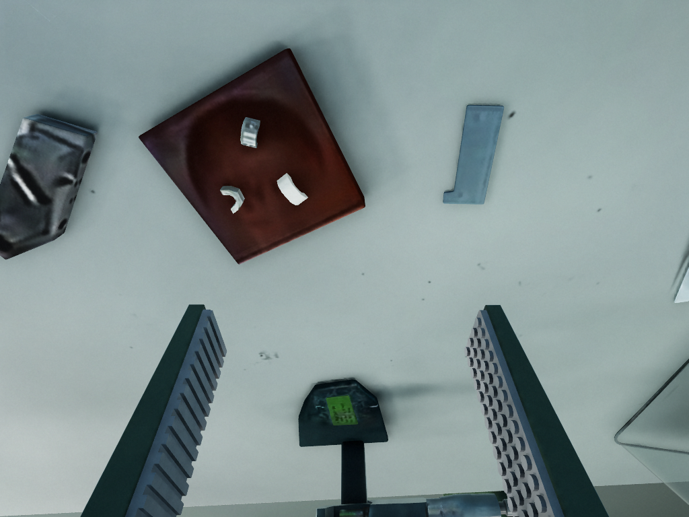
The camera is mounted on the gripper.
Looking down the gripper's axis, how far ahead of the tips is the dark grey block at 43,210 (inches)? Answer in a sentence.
In the gripper's forward direction, the gap from the tips to the dark grey block at 43,210 measures 4.7 inches.
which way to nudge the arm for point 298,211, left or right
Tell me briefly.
Point 298,211 lies to the gripper's left.
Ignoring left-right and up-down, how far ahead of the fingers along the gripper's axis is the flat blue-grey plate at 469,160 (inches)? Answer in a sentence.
Projected onto the approach axis, the distance from the fingertips to the flat blue-grey plate at 469,160 comes to 5.4 inches.
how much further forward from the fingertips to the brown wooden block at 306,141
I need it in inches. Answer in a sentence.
Measured along the approach axis, the fingertips are short of the brown wooden block at 306,141 by 4.9 inches.
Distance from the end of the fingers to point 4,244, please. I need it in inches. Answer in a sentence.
The Euclidean distance from the gripper fingertips to point 4,244 is 10.8 inches.
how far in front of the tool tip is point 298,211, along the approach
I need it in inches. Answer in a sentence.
In the pointing direction, the distance still to close between the jaws and point 298,211 is 4.6 inches.
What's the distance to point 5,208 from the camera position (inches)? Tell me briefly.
The z-distance from the camera to point 5,208 is 9.8 inches.
